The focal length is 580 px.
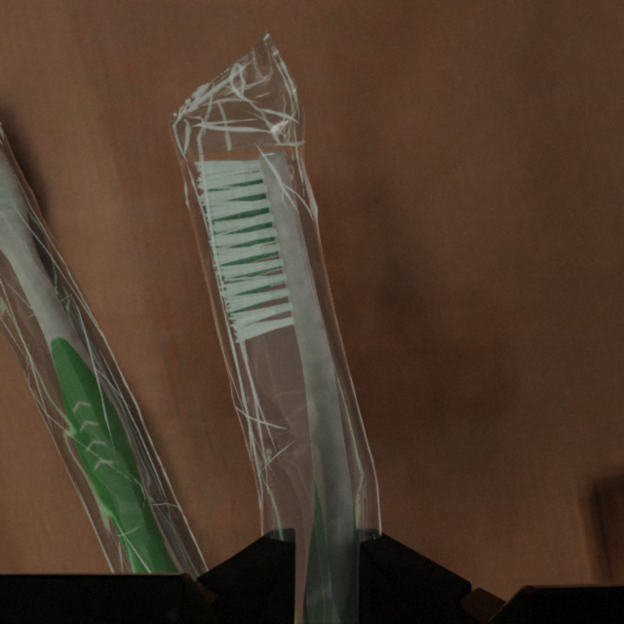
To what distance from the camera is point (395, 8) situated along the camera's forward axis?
130 millimetres

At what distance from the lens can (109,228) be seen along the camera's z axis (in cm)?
13.4

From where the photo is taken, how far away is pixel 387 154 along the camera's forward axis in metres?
0.13

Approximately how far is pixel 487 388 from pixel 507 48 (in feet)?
0.26

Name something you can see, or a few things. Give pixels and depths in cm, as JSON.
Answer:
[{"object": "green toothbrush", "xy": [281, 386], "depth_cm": 9.5}]

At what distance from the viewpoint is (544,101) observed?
133 mm

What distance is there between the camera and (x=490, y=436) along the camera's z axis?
0.14 m

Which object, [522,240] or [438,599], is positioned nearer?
[438,599]

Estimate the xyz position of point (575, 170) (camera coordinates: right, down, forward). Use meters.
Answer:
(0.061, -0.033, 0.135)

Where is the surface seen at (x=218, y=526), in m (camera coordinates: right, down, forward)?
(-0.023, 0.053, 0.144)

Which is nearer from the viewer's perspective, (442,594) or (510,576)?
(442,594)

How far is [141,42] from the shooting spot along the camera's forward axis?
130mm

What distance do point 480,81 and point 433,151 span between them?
1.9 cm

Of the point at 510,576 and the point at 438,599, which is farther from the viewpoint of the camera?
the point at 510,576

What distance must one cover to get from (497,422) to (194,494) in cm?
7.6

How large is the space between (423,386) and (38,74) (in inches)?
4.47

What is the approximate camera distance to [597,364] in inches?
5.55

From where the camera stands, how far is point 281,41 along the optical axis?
0.13 m
